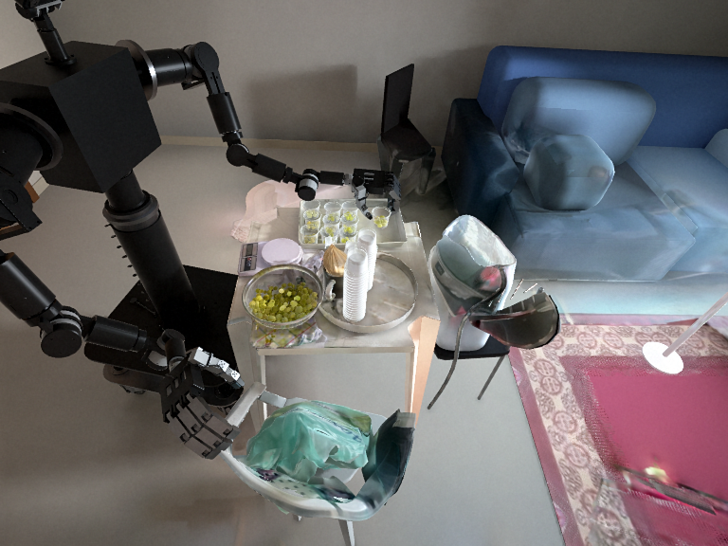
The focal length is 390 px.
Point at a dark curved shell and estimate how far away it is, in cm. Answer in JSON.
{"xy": [535, 314], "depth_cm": 122.5}
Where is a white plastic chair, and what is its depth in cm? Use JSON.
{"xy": [313, 495], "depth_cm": 96.9}
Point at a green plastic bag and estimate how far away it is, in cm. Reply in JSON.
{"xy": [277, 441], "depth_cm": 109.8}
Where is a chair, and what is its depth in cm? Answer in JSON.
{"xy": [487, 350], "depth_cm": 157.9}
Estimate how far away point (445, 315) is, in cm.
144.7
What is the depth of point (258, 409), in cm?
163.8
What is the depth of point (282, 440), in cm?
109.1
